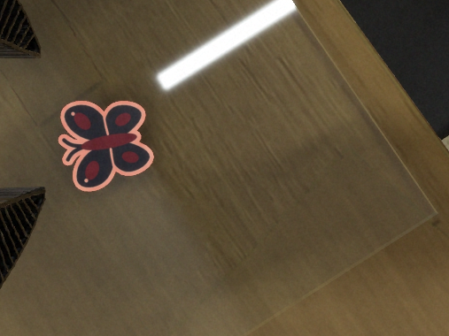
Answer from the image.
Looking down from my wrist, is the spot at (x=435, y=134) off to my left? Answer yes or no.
no
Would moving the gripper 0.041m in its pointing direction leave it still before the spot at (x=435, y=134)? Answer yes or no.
no
